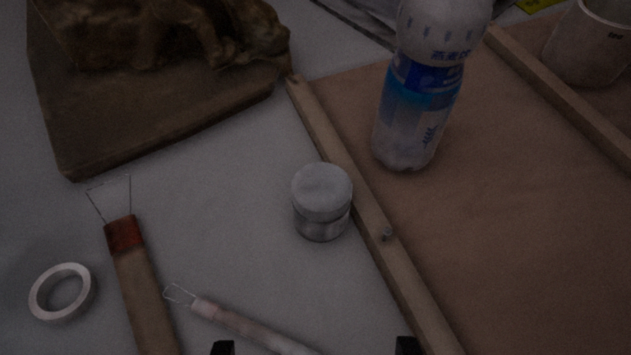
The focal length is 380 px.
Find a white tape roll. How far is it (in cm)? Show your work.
Location: (39, 310)
Edge pixels: (43, 273), (83, 313)
Size in the image = √((83 - 43)² + (313 - 273)²) = 57 px
True size ≈ 4.7 cm
Distance = focal length × true size / size in the image = 380 × 4.7 / 57 = 31.3 cm
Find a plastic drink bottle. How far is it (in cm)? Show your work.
Location: (430, 68)
Edge pixels: (386, 73), (459, 88)
Size in the image = √((459 - 386)² + (88 - 73)²) = 75 px
True size ≈ 5.9 cm
Distance = focal length × true size / size in the image = 380 × 5.9 / 75 = 29.9 cm
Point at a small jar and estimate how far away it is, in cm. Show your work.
Location: (315, 232)
Edge pixels: (292, 221), (347, 222)
Size in the image = √((347 - 292)² + (222 - 221)²) = 55 px
True size ≈ 4.8 cm
Distance = focal length × true size / size in the image = 380 × 4.8 / 55 = 33.2 cm
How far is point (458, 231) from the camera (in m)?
0.34
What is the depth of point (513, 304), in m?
0.31
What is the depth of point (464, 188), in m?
0.37
